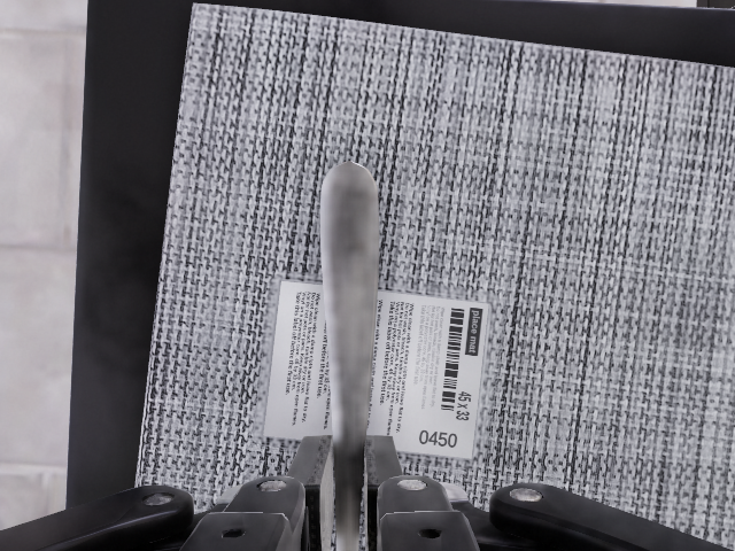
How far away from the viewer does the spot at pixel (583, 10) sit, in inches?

About 7.5in.

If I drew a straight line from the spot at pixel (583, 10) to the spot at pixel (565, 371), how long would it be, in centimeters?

About 10.4cm.

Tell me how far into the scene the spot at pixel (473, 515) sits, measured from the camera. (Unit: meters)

About 0.114m.

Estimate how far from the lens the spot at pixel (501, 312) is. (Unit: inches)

About 7.5in.

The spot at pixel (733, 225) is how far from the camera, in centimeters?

About 19.0cm.

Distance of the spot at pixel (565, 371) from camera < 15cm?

No.

